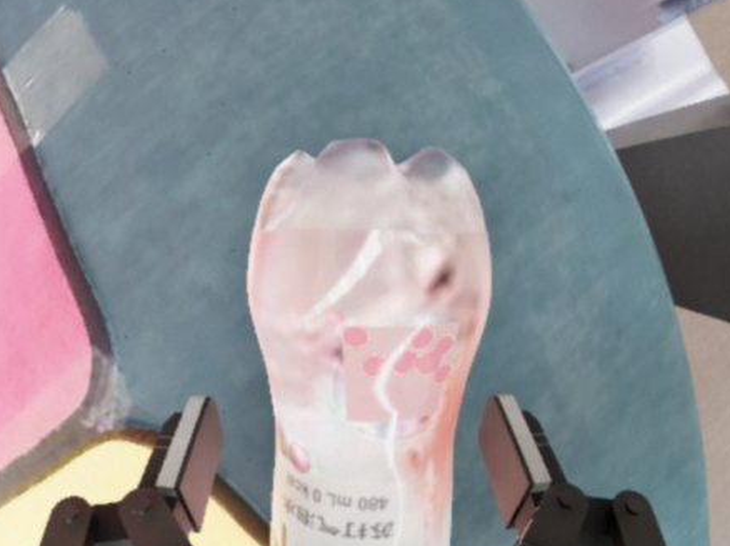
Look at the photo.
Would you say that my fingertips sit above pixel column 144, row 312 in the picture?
No
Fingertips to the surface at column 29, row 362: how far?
5.9 inches
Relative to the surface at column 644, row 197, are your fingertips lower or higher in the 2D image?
Lower
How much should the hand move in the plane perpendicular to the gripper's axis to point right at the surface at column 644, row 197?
Right 9.1 inches and up 1.6 inches
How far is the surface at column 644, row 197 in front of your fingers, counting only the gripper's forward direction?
6.5 inches
